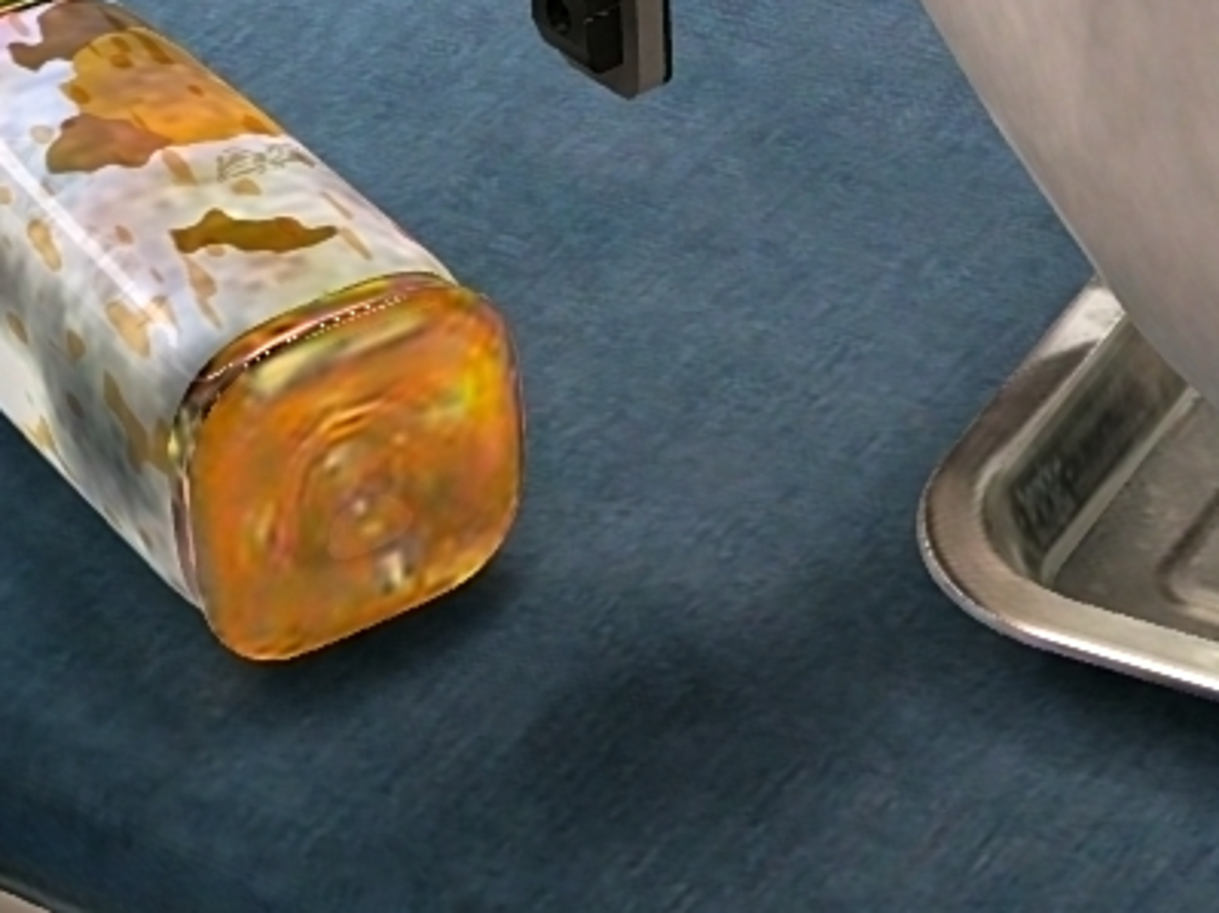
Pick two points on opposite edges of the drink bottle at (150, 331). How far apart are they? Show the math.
Real size ≈ 6.9 cm
Edge pixels: (33, 444), (324, 165)
Size in the image = √((324 - 33)² + (444 - 165)²) = 403 px
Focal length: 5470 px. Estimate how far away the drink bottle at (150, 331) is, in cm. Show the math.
Depth = focal length · real size / size in the image = 5470 · 6.9 / 403 = 93.7 cm
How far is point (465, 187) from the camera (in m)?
1.019
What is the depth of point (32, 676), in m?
0.904
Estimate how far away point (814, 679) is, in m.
0.894
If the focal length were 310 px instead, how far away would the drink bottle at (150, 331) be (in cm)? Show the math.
Depth = focal length · real size / size in the image = 310 · 6.9 / 403 = 5.3 cm
